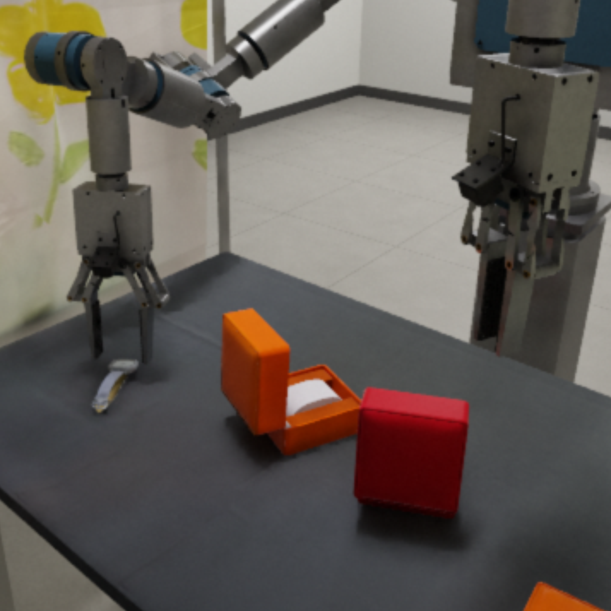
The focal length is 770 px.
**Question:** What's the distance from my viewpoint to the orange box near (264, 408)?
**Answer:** roughly 82.2 centimeters

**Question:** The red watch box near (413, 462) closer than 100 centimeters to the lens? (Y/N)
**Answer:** Y

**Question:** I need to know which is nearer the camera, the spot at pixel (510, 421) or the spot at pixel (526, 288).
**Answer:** the spot at pixel (526, 288)

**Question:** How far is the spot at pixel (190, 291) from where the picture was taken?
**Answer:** roughly 121.8 centimeters

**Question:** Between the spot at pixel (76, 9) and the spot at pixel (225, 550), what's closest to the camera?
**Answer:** the spot at pixel (225, 550)

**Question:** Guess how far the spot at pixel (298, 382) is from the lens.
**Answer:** roughly 94.0 centimeters

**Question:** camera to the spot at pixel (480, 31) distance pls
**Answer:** roughly 99.5 centimeters

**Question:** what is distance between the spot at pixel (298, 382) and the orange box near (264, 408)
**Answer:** roughly 12.4 centimeters

